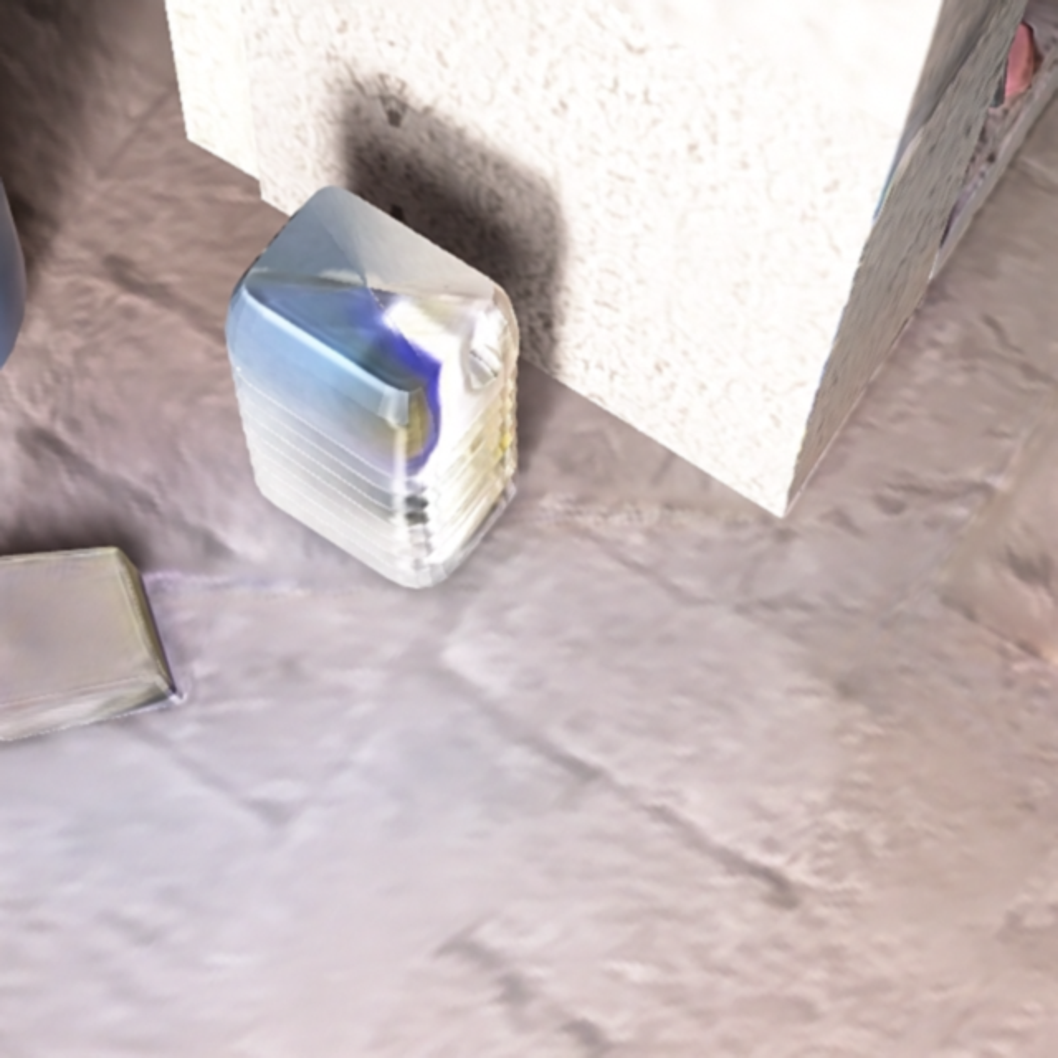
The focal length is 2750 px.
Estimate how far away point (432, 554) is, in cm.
157.6
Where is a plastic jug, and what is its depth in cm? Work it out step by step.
Location: (442, 516)
Edges: (249, 455), (517, 459)
Size in pixels = √((517 - 249)² + (459 - 455)²) = 268 px
Real size ≈ 15.4 cm
Depth = focal length · real size / size in pixels = 2750 · 15.4 / 268 = 158.0 cm
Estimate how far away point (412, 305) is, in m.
1.419
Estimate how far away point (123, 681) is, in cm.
153.7
